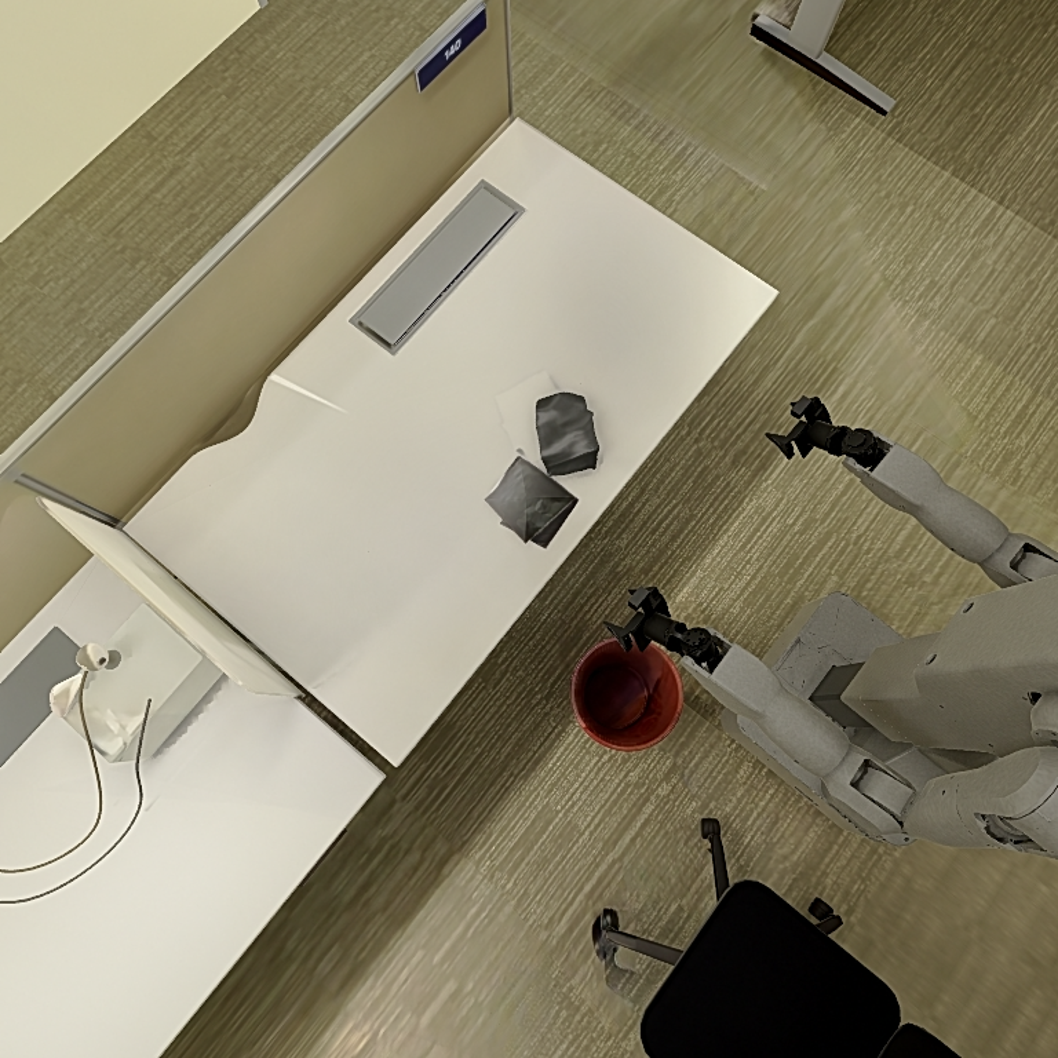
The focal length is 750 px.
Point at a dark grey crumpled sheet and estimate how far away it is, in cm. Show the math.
Pixel: (568, 451)
Opposite edges: (559, 392), (573, 472)
Size in the image = √((573 - 559)² + (472 - 392)²) = 81 px
Actual size ≈ 18.8 cm
Distance = focal length · actual size / size in the image = 750 · 18.8 / 81 = 174.1 cm
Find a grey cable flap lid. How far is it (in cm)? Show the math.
Pixel: (402, 301)
Opposite edges: (375, 331), (499, 200)
Size in the image = √((499 - 375)² + (331 - 200)²) = 180 px
Actual size ≈ 45.6 cm
Distance = focal length · actual size / size in the image = 750 · 45.6 / 180 = 190.0 cm
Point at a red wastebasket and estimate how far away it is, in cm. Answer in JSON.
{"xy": [648, 704], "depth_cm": 227.2}
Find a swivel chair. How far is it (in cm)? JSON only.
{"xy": [807, 985], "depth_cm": 168.2}
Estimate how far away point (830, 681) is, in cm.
199.5
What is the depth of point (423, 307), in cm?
177.0
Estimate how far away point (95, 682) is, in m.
1.41
